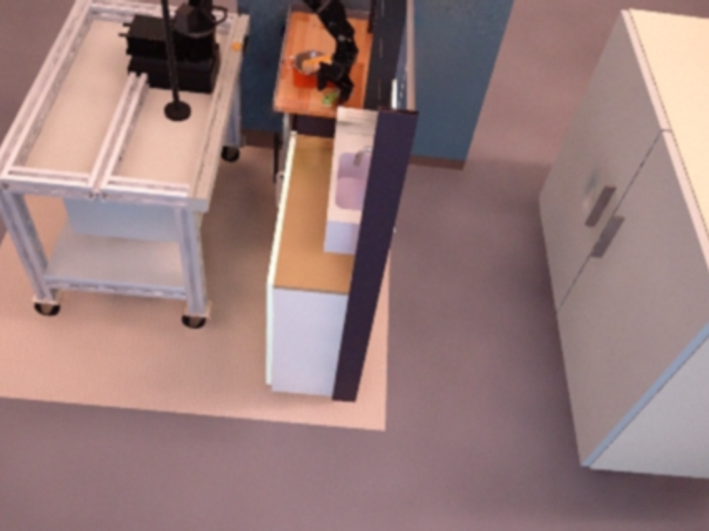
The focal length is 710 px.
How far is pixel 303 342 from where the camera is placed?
61.16 inches

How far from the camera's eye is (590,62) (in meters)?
2.75

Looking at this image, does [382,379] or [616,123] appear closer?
[616,123]

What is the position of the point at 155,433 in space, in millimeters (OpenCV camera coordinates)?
(-460, 389, 1637)

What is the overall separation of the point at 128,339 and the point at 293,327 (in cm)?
51.8

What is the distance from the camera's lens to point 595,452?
158.4 centimetres

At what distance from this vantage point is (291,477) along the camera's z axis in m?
1.60

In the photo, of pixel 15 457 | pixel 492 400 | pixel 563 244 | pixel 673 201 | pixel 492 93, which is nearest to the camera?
pixel 673 201

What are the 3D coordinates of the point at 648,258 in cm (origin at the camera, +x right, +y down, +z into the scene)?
(59.1, -1.5, 140.9)

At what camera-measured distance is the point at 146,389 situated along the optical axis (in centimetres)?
170.4

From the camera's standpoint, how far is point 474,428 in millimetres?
1725

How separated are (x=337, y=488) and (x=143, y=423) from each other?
47.6 centimetres

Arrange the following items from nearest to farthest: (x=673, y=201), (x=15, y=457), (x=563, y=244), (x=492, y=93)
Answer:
(x=673, y=201) → (x=15, y=457) → (x=563, y=244) → (x=492, y=93)

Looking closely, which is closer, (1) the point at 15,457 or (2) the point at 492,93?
(1) the point at 15,457

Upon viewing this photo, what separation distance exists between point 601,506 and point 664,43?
1.08 metres

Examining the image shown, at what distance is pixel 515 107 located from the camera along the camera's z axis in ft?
8.29

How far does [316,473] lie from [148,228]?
27.65 inches

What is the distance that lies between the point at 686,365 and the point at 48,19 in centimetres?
239.1

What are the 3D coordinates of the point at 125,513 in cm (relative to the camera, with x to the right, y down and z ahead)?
(-49.1, 53.2, 152.0)

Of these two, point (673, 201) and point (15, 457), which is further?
point (15, 457)

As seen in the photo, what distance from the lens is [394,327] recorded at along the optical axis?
6.187 feet

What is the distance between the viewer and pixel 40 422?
64.05 inches

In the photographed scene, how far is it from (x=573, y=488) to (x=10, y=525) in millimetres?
1245
